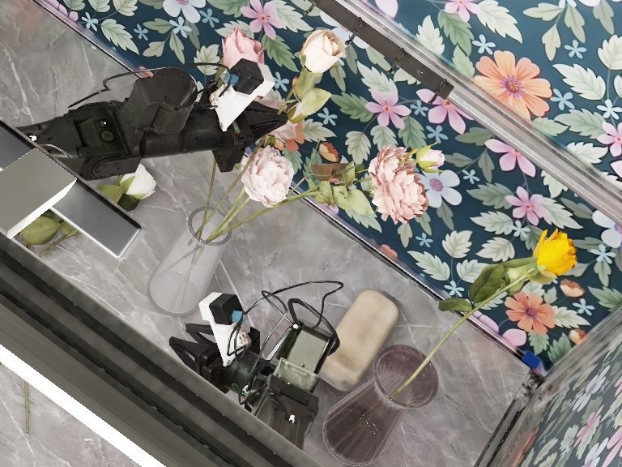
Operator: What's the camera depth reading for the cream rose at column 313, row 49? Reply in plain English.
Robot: It's roughly 170 centimetres from the lens.
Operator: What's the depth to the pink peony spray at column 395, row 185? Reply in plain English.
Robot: It's about 177 centimetres away.
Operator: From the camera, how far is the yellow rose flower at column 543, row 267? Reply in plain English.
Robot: 190 centimetres from the camera.
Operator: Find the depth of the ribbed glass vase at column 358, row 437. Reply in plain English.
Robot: Approximately 204 centimetres.
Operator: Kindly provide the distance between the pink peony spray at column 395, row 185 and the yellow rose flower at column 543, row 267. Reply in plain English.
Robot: Straight line: 27 centimetres.
